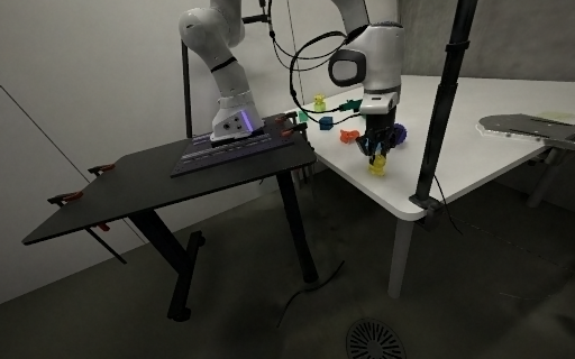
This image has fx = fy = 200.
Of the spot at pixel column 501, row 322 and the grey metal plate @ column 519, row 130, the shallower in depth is the grey metal plate @ column 519, row 130.
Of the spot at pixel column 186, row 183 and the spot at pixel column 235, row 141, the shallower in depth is the spot at pixel column 186, row 183.
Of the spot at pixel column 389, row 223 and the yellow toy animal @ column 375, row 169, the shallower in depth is the yellow toy animal @ column 375, row 169.
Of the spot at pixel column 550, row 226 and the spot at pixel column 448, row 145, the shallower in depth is the spot at pixel column 448, row 145.
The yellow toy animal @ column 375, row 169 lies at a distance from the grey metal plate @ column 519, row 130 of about five hundred three millimetres.
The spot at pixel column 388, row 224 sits one thousand two hundred fifty-six millimetres from the camera.
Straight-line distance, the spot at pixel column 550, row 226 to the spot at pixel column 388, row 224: seven hundred sixty-eight millimetres.
